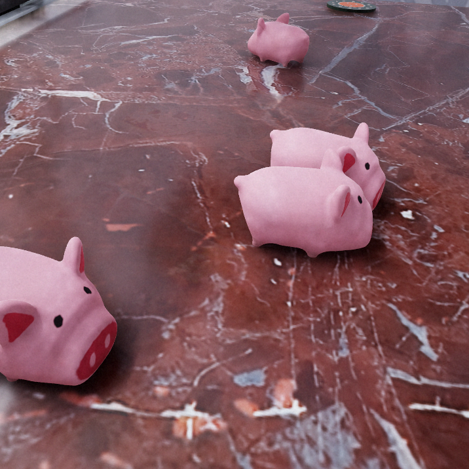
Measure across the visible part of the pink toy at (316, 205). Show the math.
Physical size ≈ 4.0 cm
Endpoints: (248, 226), (363, 192)
Apparent size = √((363 − 248)² + (226 − 192)²) = 120 px
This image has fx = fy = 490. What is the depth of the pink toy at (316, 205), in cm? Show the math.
Distance = focal length × physical size / apparent size = 490 × 4.0 / 120 = 16.3 cm
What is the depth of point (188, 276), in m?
0.160
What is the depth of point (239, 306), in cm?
14.9
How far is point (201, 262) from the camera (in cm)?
16.6
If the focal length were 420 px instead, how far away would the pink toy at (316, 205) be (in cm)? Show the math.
Distance = focal length × physical size / apparent size = 420 × 4.0 / 120 = 14.0 cm
